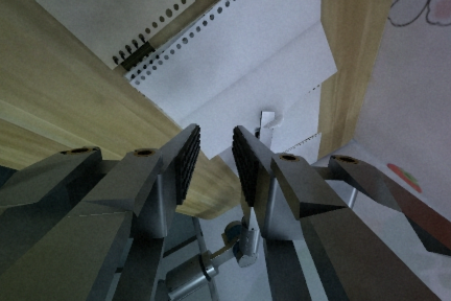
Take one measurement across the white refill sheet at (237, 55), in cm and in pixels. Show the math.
Actual span: about 17.6 cm
Edge pixels: (202, 16), (287, 111)
Span in the image = sqrt((287 - 202)^2 + (111 - 16)^2) = 127 px
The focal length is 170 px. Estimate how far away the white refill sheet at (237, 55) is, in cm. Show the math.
Distance from the camera = focal length * actual span / span in the image = 170 * 17.6 / 127 = 23.6 cm
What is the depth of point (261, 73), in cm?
25.8
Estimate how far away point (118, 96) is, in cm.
22.5
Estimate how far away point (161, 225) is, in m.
0.053
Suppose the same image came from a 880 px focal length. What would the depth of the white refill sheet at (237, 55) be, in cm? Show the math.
Distance from the camera = focal length * actual span / span in the image = 880 * 17.6 / 127 = 122.0 cm
